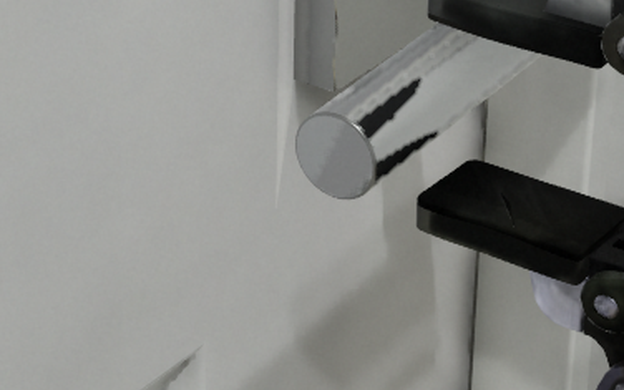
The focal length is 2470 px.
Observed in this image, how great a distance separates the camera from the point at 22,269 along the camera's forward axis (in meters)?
0.492

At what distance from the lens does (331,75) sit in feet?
1.813

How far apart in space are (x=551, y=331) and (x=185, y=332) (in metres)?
0.142

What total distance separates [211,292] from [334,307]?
0.193 ft

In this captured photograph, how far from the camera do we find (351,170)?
18.29 inches

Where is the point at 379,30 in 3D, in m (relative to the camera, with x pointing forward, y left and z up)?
(0.563, -0.015, 0.037)

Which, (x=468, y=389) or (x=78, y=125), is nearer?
(x=78, y=125)

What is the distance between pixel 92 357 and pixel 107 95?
0.196 ft

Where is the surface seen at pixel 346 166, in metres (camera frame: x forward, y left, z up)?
(0.465, -0.006, 0.005)

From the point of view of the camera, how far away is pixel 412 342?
2.132 feet

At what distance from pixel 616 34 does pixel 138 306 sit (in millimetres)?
141

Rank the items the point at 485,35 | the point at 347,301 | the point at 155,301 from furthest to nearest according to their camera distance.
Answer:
the point at 347,301
the point at 155,301
the point at 485,35

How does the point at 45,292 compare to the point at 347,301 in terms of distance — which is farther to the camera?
the point at 347,301

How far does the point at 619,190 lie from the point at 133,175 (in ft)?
0.566

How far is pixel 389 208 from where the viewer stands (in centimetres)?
61.7

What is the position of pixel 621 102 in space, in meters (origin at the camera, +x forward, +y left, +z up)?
(0.632, -0.079, 0.024)

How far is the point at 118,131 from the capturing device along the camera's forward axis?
50.7 cm

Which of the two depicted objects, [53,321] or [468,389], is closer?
[53,321]

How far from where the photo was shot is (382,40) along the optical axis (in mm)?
566

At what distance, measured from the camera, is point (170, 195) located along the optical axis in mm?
530

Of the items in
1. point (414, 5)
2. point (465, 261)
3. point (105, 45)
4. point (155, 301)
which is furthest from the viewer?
point (465, 261)

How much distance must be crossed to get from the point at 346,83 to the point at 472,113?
0.090 m

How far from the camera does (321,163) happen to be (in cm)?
46.8
